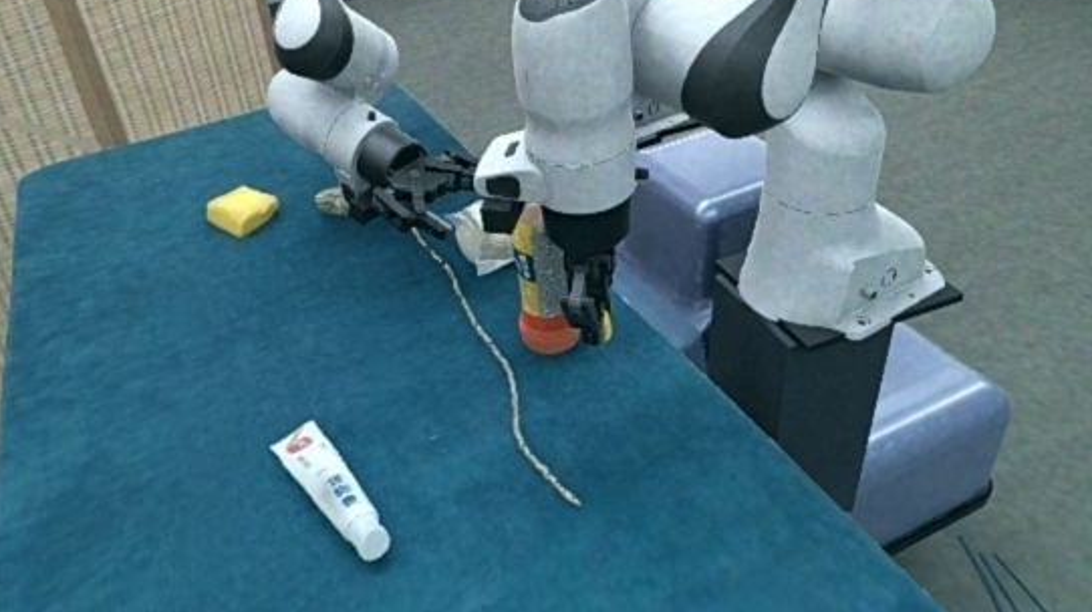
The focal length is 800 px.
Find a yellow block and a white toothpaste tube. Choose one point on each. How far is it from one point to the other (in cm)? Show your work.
Yellow block: pixel (246, 216), depth ≈ 116.6 cm
White toothpaste tube: pixel (345, 502), depth ≈ 71.8 cm
Difference in the image plane ≈ 31.7 cm
Depth difference = 116.6 - 71.8 = 44.8 cm
Total distance = √(difference in the image plane² + depth difference²) = √(31.7² + 44.8²) = 54.9 cm
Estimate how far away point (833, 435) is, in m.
0.971
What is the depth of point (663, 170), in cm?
114.7
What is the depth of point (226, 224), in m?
1.189
